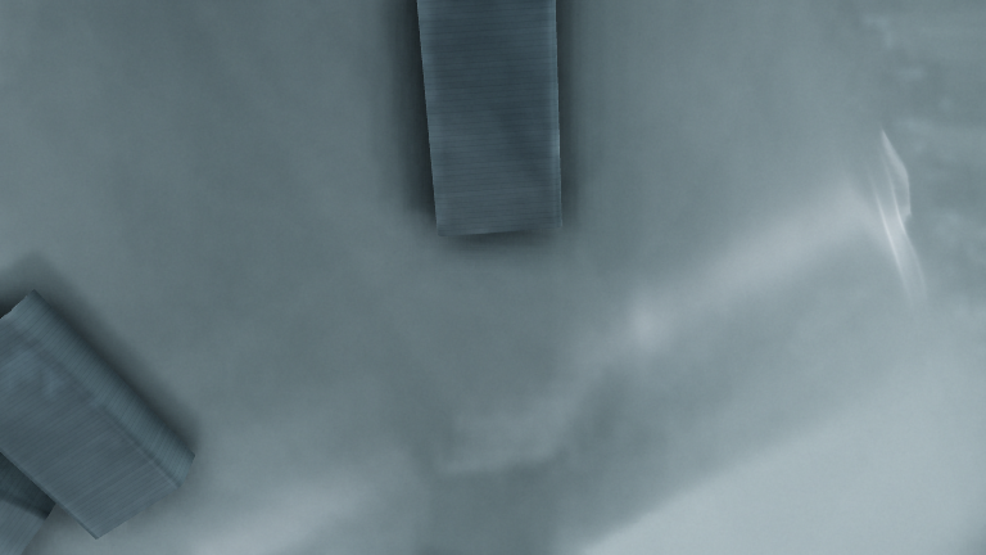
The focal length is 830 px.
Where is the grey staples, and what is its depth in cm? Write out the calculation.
Pixel: (470, 153)
Opposite edges: (427, 118), (558, 114)
Apparent span = √((558 − 427)² + (118 − 114)²) = 131 px
True span ≈ 1.3 cm
Depth = focal length × true span ÷ apparent span = 830 × 1.3 ÷ 131 = 8.2 cm
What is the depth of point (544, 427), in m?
0.103
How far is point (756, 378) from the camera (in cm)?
10.3
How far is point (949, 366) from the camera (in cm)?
10.4
